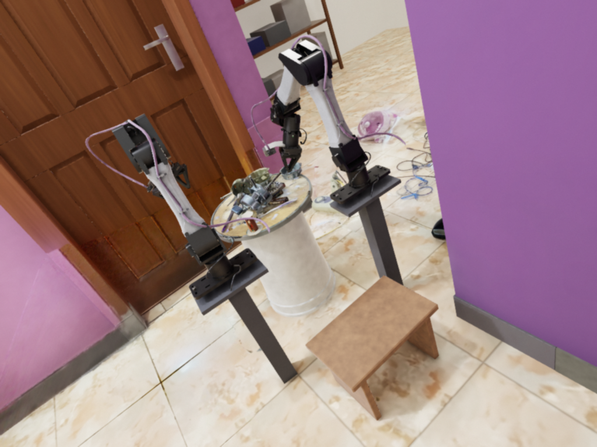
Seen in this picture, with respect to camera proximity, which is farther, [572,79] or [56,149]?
[56,149]

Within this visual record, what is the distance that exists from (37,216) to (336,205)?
110.5 cm

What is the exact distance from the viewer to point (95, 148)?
1.564 metres

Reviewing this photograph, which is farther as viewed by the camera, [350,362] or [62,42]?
[62,42]

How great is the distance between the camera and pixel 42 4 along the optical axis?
1343 millimetres

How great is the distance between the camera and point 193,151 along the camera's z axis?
1.797 metres

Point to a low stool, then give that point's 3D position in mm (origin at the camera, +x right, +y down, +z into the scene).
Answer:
(367,319), at (200, 280, 1118)

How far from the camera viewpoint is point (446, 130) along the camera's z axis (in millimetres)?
862

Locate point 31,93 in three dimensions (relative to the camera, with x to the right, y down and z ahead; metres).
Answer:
(-0.976, -0.477, 1.399)

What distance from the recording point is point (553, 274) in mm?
861

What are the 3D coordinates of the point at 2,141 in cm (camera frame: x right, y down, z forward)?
(-107.7, -30.0, 138.9)

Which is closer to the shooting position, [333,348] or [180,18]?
[333,348]

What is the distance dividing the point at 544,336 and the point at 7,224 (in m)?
1.765

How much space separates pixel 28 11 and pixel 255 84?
857 mm

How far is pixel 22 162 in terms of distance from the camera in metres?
1.442

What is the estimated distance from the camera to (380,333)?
3.490 feet

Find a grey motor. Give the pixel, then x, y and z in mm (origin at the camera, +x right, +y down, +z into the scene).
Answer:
(259,198), at (-130, -83, 1285)

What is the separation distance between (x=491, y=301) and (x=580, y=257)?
353 millimetres

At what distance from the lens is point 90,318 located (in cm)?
164.5
